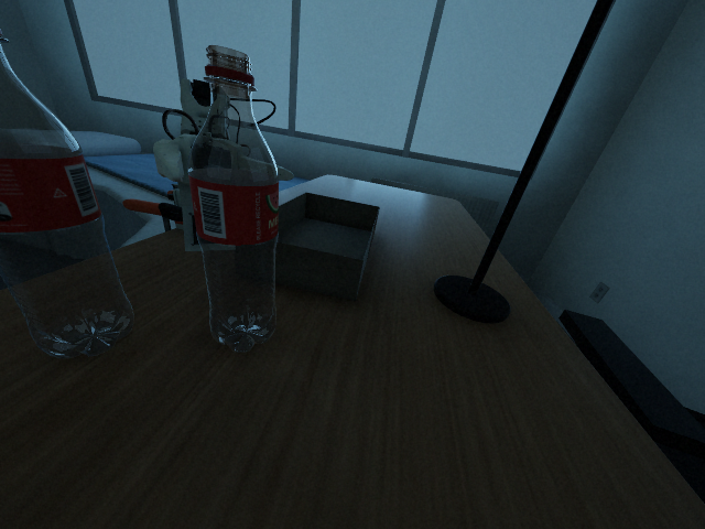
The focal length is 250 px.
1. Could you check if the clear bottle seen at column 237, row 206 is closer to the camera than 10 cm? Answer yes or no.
No.
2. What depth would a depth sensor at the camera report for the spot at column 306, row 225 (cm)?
I'd estimate 60.2 cm.
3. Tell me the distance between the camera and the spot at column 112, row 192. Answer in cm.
Maybe 122.9 cm.
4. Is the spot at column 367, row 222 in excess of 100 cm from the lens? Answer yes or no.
No.
